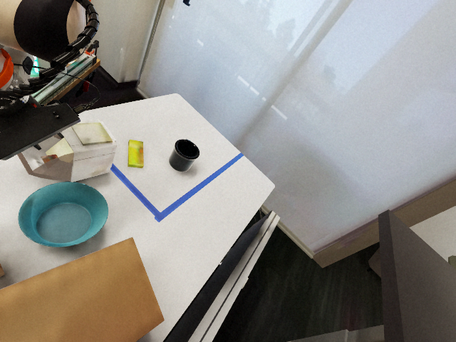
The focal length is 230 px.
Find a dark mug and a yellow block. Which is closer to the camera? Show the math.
Dark mug: pixel (187, 148), depth ≈ 94.6 cm
Yellow block: pixel (137, 156), depth ≈ 84.6 cm
Compare the depths: 84.6 < 94.6
Closer to the camera: yellow block
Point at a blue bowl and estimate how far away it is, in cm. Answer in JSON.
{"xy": [58, 211], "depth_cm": 60.9}
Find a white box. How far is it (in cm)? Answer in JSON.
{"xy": [72, 167], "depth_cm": 62.8}
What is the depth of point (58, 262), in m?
0.544
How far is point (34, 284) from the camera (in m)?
0.389
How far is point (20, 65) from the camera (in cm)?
37.1
